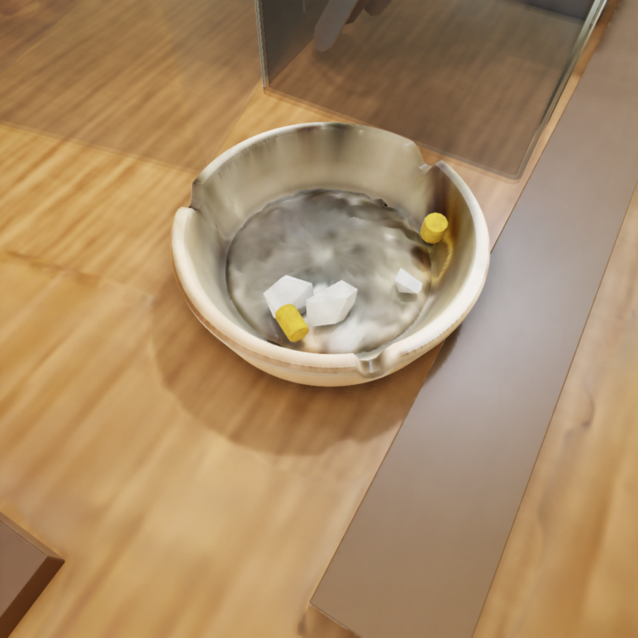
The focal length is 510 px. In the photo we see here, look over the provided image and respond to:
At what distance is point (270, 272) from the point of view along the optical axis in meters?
0.17

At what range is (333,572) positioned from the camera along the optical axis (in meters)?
0.12

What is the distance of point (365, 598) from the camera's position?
12.0 cm

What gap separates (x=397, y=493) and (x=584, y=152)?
0.500 feet

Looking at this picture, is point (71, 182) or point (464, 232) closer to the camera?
point (464, 232)

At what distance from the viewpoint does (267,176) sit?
7.25 inches

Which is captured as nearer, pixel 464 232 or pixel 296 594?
pixel 296 594

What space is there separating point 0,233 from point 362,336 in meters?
0.14

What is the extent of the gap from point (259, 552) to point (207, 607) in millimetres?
18

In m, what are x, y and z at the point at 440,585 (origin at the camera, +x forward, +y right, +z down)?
(0.121, 0.029, 0.064)

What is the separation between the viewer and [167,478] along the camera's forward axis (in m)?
0.14

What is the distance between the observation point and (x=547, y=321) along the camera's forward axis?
159 mm

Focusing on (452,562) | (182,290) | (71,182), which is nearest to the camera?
(452,562)

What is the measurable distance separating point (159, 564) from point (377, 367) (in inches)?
3.01

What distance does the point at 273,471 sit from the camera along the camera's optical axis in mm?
144

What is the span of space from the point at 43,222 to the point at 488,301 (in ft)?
0.53

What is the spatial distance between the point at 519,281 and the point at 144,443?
127mm

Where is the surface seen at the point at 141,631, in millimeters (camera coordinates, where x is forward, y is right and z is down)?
(124, -43, 76)

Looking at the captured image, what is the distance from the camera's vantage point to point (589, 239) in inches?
6.91

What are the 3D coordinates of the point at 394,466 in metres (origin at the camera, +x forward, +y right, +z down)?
(0.135, 0.020, 0.039)

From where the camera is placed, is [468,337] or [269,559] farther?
[468,337]

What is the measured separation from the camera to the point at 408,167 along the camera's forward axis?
17.8 centimetres

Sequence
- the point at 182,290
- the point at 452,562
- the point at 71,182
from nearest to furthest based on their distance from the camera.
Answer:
the point at 452,562 < the point at 182,290 < the point at 71,182
